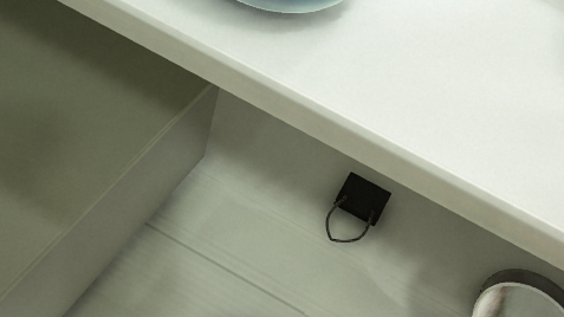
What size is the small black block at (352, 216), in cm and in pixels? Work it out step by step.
Real size ≈ 5.7 cm
Edges: (339, 242), (371, 182)
Size in pixels = √((371 − 339)² + (242 − 182)²) = 68 px
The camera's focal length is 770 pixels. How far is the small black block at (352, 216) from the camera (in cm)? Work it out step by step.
Depth = focal length × real size ÷ size in pixels = 770 × 5.7 ÷ 68 = 64.5 cm
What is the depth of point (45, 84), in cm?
49.5
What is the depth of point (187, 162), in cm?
58.4
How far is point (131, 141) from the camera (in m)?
0.48
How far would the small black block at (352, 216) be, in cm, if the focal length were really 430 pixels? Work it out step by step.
Depth = focal length × real size ÷ size in pixels = 430 × 5.7 ÷ 68 = 36.0 cm
